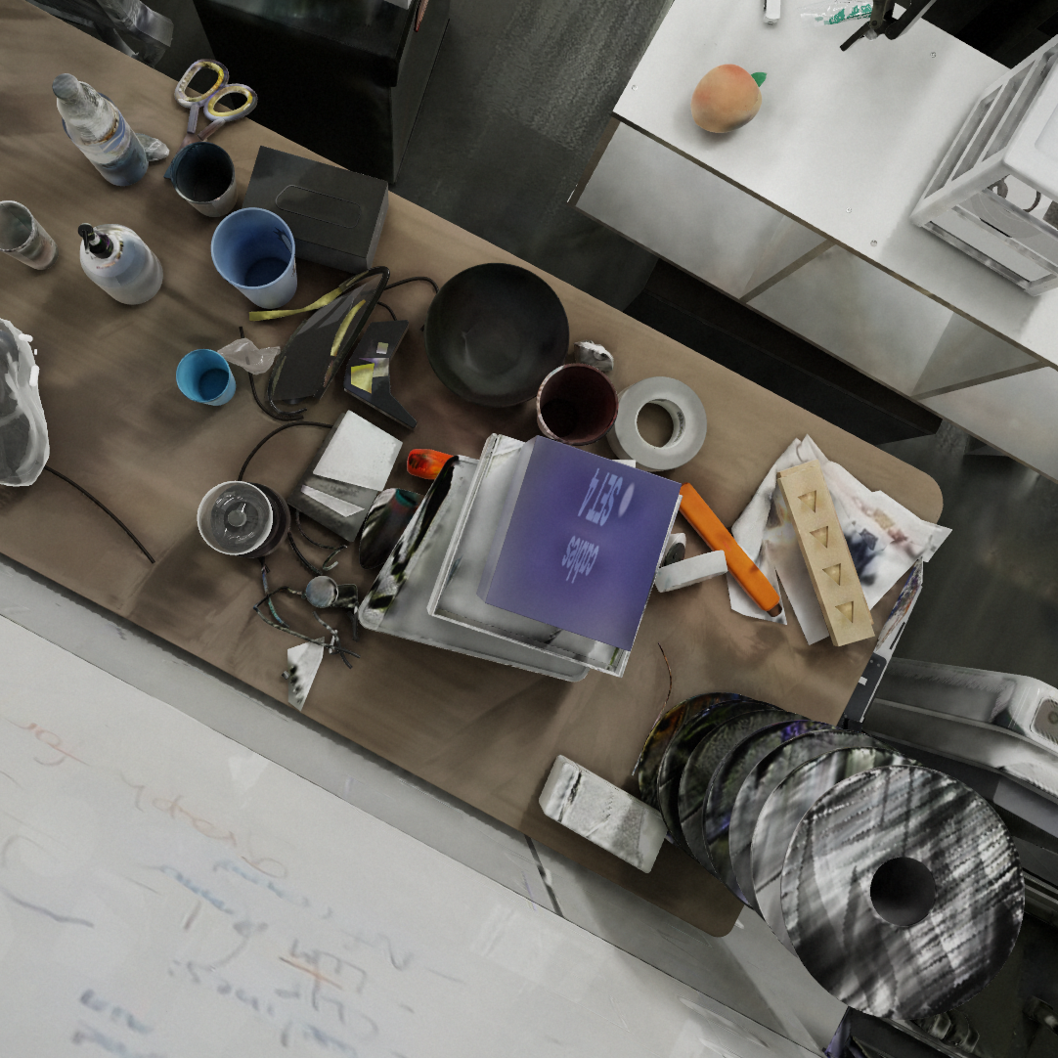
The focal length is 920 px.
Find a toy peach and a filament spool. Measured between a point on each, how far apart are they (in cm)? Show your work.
Toy peach: pixel (738, 94), depth ≈ 104.1 cm
Filament spool: pixel (949, 871), depth ≈ 74.5 cm
Difference across the image ≈ 75.8 cm
Depth difference = 104.1 − 74.5 = 29.6 cm
Distance = √(difference across the image² + depth difference²) = √(75.8² + 29.6²) = 81.4 cm
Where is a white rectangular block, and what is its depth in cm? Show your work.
Location: (576, 798)
Opposite edges: (546, 780), (660, 846)
Span in the image = √((660 − 546)² + (846 − 780)²) = 132 px
Physical span ≈ 15.1 cm
Distance = focal length × physical span / span in the image = 920 × 15.1 / 132 = 105.2 cm
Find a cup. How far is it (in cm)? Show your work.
Location: (19, 230)
Opposite edges: (11, 256), (32, 214)
Span in the image = √((32 − 11)² + (256 − 214)²) = 47 px
Physical span ≈ 5.6 cm
Distance = focal length × physical span / span in the image = 920 × 5.6 / 47 = 109.6 cm
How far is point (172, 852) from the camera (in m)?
0.631
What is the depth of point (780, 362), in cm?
144.3
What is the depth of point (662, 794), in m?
1.073
